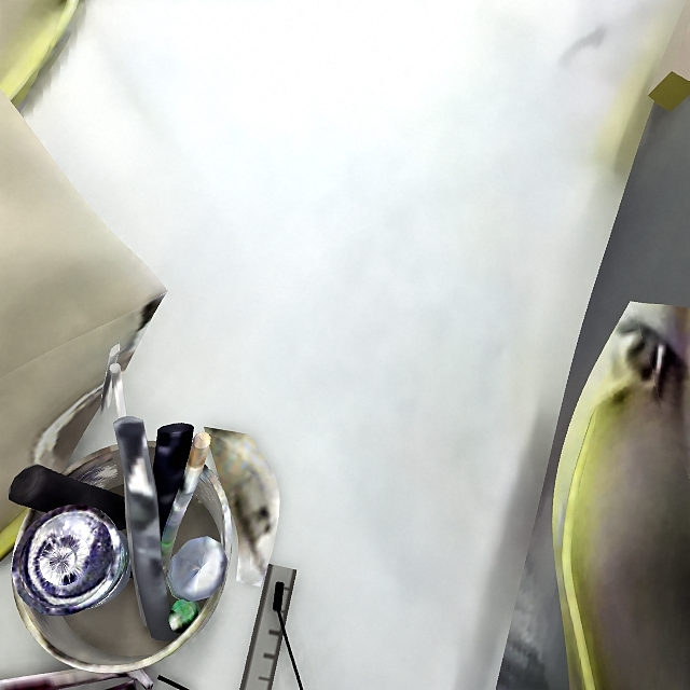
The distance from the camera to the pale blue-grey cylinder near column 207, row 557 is 29.0 centimeters.
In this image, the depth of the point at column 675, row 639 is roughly 26.3 centimeters.
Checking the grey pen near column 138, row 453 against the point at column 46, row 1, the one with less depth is the grey pen near column 138, row 453.
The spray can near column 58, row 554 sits 26.3 centimeters from the camera.
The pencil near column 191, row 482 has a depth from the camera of 31.6 centimeters.
